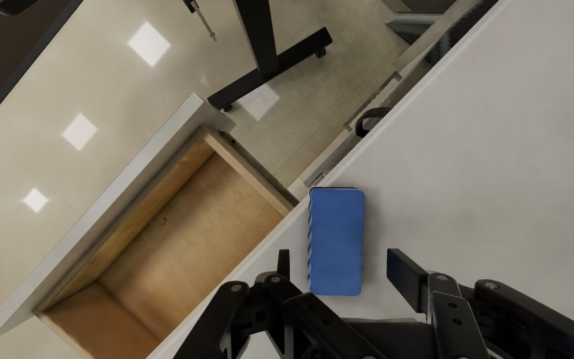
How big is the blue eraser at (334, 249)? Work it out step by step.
Actual size ≈ 10.8 cm
Opposite edges: (333, 295), (337, 187)
Apparent size = √((337 - 333)² + (295 - 187)²) = 108 px
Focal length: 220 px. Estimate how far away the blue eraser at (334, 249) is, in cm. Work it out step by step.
Distance from the camera = focal length · actual size / apparent size = 220 · 10.8 / 108 = 22.0 cm
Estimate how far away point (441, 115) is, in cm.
21.9
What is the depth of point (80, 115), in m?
1.093
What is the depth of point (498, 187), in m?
0.223
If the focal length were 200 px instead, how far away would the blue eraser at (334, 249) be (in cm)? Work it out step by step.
Distance from the camera = focal length · actual size / apparent size = 200 · 10.8 / 108 = 20.0 cm
